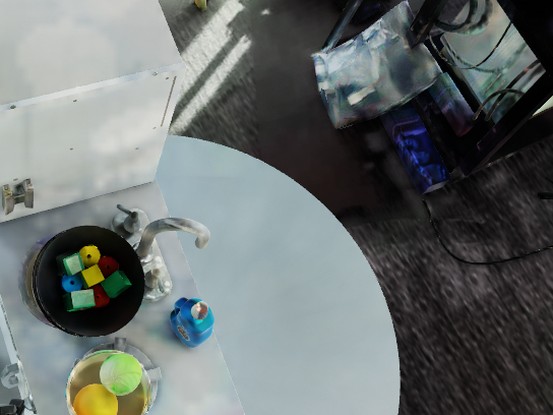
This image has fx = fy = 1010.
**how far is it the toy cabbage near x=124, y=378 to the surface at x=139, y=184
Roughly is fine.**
0.4 meters

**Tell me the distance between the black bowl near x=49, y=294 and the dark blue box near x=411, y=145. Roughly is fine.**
1.8 meters

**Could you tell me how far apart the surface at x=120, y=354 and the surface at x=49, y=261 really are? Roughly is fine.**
0.2 meters

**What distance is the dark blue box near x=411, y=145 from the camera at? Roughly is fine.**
3.2 meters

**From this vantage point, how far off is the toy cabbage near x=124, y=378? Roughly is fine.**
1.4 meters

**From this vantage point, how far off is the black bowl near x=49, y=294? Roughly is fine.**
1.5 meters

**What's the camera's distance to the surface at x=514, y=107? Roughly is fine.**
2.8 meters

